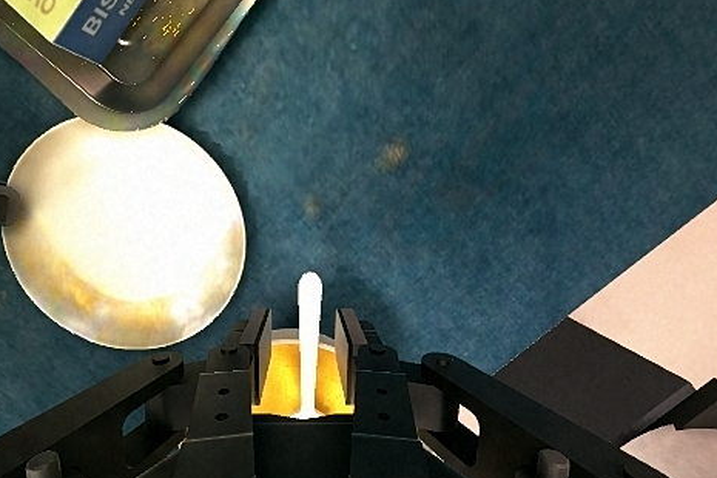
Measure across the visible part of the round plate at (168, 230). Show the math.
Actual size ≈ 13.9 cm
Edges: (8, 226), (246, 243)
Apparent size = √((246 − 8)² + (243 − 226)²) = 239 px
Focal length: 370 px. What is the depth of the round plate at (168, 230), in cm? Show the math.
Distance = focal length × actual size ÷ apparent size = 370 × 13.9 ÷ 239 = 21.5 cm
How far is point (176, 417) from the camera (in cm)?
10.5
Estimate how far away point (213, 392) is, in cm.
8.2
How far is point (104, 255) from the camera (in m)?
0.229
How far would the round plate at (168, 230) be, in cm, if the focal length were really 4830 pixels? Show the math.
Distance = focal length × actual size ÷ apparent size = 4830 × 13.9 ÷ 239 = 280.9 cm
